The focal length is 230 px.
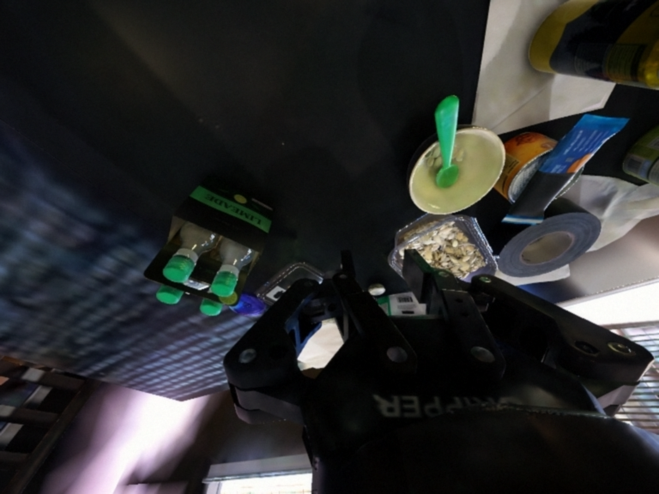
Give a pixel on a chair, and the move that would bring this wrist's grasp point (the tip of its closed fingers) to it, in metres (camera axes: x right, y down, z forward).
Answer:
(58, 427), offset (-1.186, 0.758, 0.804)

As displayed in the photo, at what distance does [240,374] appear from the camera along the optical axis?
0.071m

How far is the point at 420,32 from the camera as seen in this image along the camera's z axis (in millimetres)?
247

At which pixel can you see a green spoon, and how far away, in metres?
[446,114], 0.219 metres

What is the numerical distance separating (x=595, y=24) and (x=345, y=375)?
0.328 meters

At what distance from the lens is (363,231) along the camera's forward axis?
43.1cm

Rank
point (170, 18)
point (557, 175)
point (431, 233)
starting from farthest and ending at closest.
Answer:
point (431, 233) > point (557, 175) > point (170, 18)

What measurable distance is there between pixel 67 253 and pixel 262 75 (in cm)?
52.3

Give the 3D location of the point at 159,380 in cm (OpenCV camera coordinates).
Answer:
(-69.1, 54.1, 92.9)

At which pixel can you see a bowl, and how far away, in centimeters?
(480, 171), 31.3 centimeters

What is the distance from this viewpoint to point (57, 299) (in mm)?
554

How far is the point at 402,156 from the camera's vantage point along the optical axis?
0.337 m

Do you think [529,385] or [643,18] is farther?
[643,18]

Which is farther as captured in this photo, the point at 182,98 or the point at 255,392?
the point at 182,98

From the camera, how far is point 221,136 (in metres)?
0.314

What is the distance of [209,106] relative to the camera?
290mm

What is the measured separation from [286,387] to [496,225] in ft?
1.563

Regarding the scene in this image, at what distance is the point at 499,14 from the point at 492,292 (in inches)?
12.11

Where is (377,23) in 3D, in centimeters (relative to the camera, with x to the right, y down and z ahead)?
(5.1, -23.6, 24.2)

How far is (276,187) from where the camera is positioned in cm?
36.6
